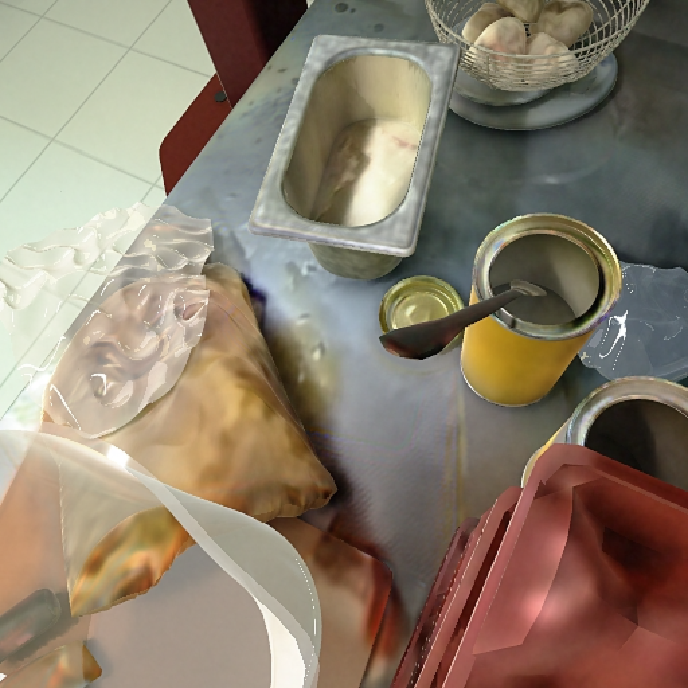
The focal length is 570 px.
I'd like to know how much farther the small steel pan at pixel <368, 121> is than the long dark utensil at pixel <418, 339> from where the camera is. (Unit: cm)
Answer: In this image, the small steel pan at pixel <368, 121> is behind the long dark utensil at pixel <418, 339> by roughly 29.5 cm.
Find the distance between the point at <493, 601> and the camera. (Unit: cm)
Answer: The camera is separated from the point at <493, 601> by 9.9 cm.
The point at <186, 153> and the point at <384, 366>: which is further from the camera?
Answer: Given the point at <186, 153> and the point at <384, 366>, the farther one from the lens is the point at <186, 153>.
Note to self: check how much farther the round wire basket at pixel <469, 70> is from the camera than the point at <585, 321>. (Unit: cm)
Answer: Behind the point at <585, 321>, at a greater camera distance, sits the round wire basket at pixel <469, 70>, by 16.1 cm.
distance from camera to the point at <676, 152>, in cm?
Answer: Looking through the camera, the point at <676, 152> is about 46.3 cm away.
